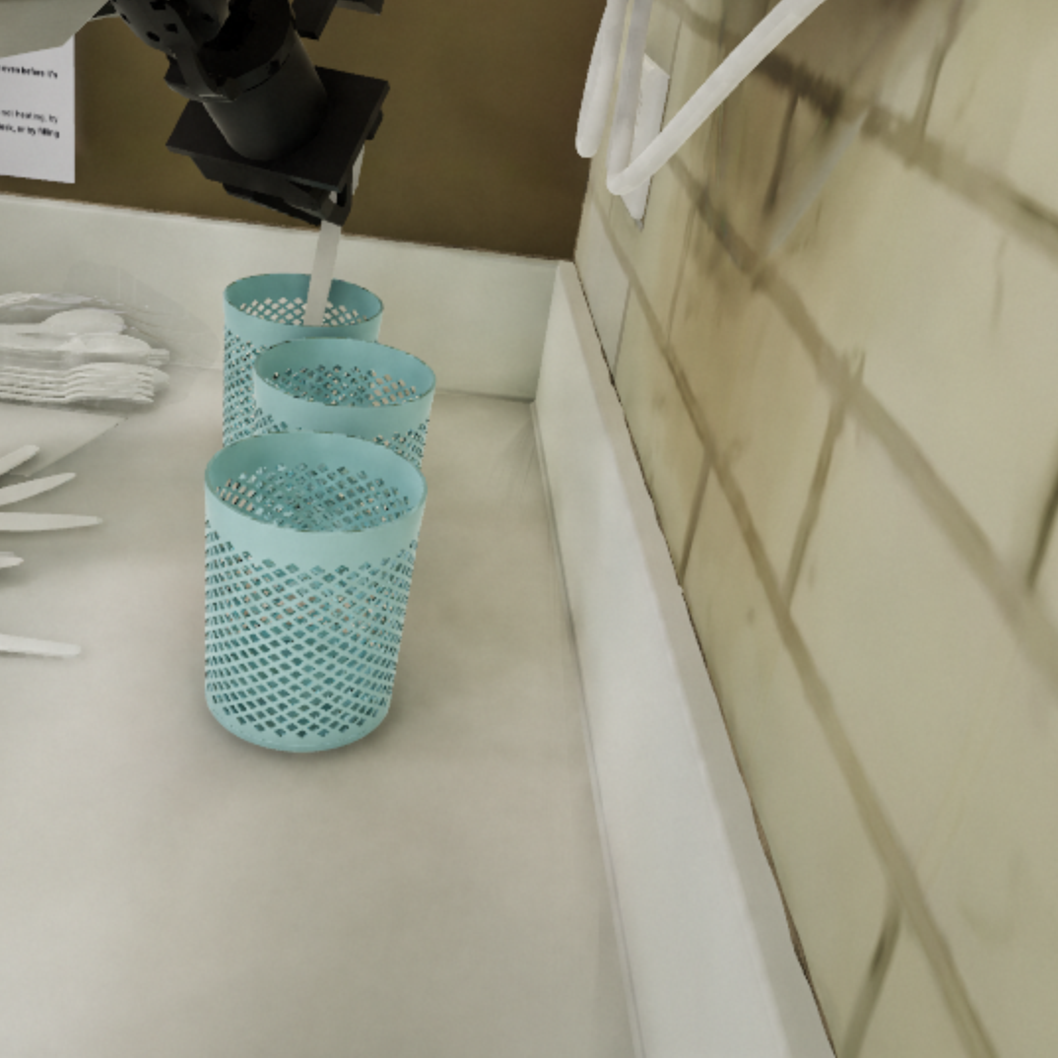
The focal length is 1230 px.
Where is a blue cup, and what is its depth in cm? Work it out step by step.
Position in the image: (268, 690)
Opposite edges: (316, 431), (316, 750)
Apparent size = 750 − 431 = 319 px
Physical size ≈ 13.8 cm
Depth = focal length × physical size ÷ apparent size = 1230 × 13.8 ÷ 319 = 53.2 cm
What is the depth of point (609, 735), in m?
0.52
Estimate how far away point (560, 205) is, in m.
0.85
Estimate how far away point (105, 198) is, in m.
0.84
